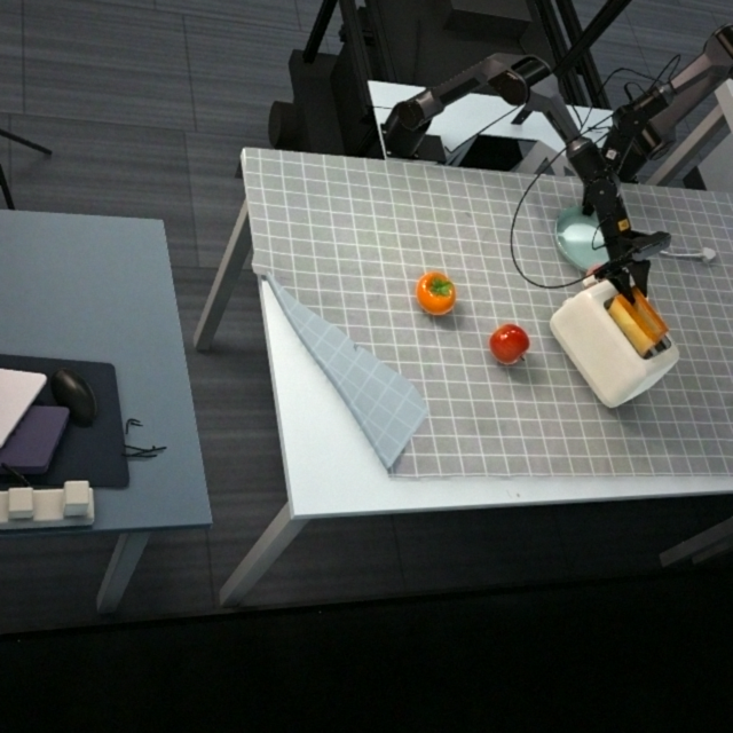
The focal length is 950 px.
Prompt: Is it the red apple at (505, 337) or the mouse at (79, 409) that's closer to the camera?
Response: Looks like the mouse.

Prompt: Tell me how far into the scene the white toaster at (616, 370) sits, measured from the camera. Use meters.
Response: It's about 1.88 m away.

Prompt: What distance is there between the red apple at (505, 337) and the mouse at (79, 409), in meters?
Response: That's roughly 0.82 m.

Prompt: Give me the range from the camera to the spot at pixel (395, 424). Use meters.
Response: About 1.77 m from the camera.

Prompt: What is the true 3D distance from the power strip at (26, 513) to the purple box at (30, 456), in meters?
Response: Straight line: 0.10 m.

